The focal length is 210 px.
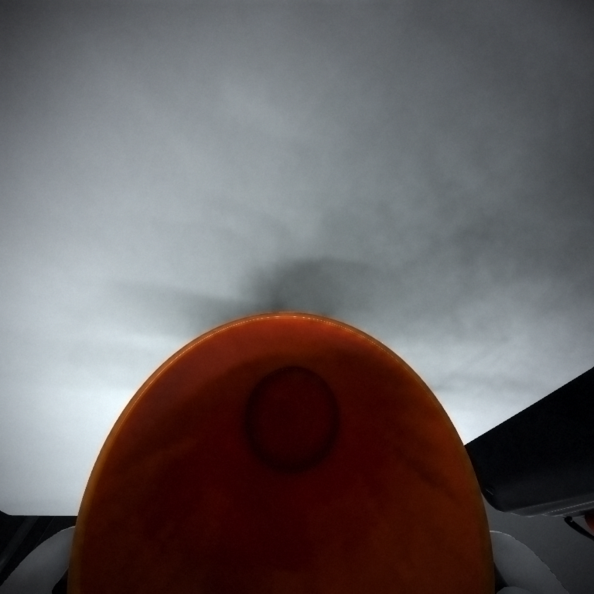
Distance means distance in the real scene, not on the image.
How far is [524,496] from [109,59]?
0.476 meters

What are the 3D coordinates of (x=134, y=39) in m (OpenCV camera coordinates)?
(-0.048, -0.076, 0.060)

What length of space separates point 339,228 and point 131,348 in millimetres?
145

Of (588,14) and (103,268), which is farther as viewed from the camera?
(103,268)

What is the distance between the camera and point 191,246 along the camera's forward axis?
0.315 ft

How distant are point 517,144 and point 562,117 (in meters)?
0.014

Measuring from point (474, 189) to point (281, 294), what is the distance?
98 mm

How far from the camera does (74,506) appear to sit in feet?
1.053

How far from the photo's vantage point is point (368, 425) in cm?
8.1

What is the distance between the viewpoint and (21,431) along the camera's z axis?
185 millimetres

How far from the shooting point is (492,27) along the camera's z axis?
0.062 m

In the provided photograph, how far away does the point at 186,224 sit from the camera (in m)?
0.090

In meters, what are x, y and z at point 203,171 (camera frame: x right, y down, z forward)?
(-0.036, -0.048, 0.080)

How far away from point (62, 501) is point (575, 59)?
0.623m

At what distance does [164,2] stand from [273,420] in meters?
0.161

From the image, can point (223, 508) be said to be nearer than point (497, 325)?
Yes

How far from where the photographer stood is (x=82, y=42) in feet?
0.198

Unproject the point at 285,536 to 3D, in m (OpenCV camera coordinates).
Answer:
(-0.004, 0.084, 0.072)

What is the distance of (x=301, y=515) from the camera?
80mm

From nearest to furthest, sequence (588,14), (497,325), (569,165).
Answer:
(588,14)
(569,165)
(497,325)

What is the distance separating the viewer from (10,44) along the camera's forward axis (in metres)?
0.060

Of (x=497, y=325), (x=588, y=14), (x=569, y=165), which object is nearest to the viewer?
(x=588, y=14)
